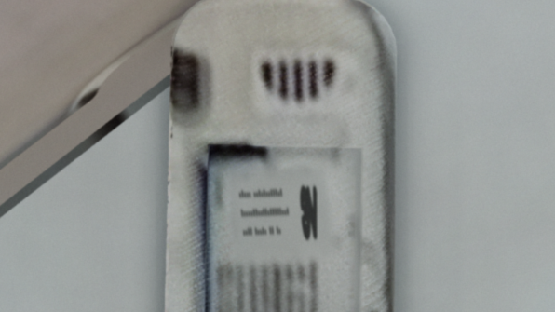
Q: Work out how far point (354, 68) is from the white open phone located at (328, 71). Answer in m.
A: 0.006 m
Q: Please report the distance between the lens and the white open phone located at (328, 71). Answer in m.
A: 0.172 m
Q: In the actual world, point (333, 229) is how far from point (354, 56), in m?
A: 0.039 m
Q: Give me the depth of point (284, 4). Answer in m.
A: 0.173 m
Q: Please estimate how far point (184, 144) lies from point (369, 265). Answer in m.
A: 0.049 m
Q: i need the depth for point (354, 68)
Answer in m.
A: 0.172 m
